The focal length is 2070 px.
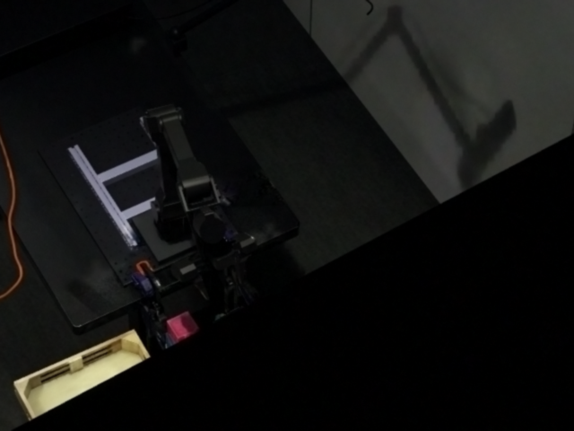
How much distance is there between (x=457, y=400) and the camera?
9.811 ft

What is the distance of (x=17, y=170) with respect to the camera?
196.72 inches

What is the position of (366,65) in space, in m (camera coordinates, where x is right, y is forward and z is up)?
(0.228, 5.967, 0.430)

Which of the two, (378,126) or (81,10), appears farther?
(378,126)

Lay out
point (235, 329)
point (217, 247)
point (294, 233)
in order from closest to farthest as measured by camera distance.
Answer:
1. point (235, 329)
2. point (217, 247)
3. point (294, 233)

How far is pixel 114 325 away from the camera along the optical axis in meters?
5.660

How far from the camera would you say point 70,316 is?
4752mm

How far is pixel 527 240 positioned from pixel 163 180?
2.026m

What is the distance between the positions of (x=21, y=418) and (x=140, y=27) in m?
1.090

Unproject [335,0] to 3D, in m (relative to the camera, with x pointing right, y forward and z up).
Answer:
(0.141, 5.965, 0.618)

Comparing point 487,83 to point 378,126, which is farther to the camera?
point 378,126

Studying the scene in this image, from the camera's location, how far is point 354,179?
5957mm

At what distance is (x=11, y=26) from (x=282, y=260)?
3.627 feet

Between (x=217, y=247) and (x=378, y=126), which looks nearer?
(x=217, y=247)

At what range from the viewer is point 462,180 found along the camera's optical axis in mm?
5698

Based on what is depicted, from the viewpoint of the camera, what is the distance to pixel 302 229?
585.3cm

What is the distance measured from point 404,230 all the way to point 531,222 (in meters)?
0.207

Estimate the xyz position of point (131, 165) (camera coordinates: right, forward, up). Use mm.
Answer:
(-373, 4968, 119)

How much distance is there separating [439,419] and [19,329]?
281.1 cm

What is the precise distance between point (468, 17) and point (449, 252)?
2658 mm

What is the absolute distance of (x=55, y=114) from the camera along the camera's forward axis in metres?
5.100

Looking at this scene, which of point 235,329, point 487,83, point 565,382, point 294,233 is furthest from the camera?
point 487,83

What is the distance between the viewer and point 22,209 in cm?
492.7
